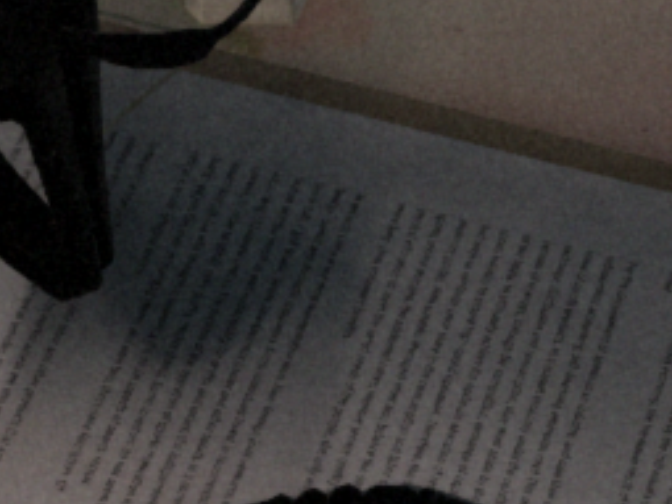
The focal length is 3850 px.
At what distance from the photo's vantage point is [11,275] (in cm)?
110.6

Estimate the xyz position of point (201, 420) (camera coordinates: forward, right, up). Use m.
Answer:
(1.070, -0.037, -0.047)

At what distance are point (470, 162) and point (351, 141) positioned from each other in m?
0.036

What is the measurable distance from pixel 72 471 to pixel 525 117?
0.211 m

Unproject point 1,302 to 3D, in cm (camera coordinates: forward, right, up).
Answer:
(109.8, -9.5, -1.4)

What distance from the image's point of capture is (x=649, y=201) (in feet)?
3.758

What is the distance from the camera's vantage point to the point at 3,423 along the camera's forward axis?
1.065m

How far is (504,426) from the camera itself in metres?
1.076

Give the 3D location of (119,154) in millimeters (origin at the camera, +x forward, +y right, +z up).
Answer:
(1145, -64, 29)

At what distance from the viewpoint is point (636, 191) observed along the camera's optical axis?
3.768ft

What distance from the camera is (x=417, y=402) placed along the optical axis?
1.081 meters

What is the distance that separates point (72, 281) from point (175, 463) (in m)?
0.058

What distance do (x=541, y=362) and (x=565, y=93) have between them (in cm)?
12.9

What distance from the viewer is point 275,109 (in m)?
1.164

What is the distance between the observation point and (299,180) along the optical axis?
3.747 ft

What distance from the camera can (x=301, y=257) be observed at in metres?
1.119
